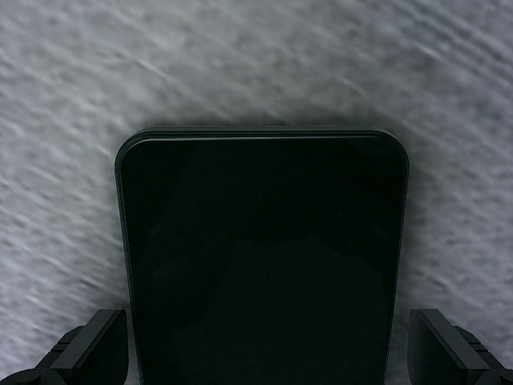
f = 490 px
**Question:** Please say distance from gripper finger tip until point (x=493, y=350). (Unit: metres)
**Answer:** 0.073 m.

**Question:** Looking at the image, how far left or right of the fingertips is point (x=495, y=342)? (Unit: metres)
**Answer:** 0.072 m to the right.

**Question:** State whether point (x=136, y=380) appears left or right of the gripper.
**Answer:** Left.

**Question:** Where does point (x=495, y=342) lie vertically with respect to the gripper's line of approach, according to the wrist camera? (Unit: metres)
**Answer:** 0.005 m down.

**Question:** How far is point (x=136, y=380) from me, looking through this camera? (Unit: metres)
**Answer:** 0.162 m.

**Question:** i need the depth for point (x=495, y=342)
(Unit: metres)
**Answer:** 0.156 m.

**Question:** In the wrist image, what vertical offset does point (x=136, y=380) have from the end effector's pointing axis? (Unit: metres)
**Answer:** 0.021 m down.

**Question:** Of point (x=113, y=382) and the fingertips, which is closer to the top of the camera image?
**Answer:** The fingertips.

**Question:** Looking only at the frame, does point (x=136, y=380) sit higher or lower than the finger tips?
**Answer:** Lower.

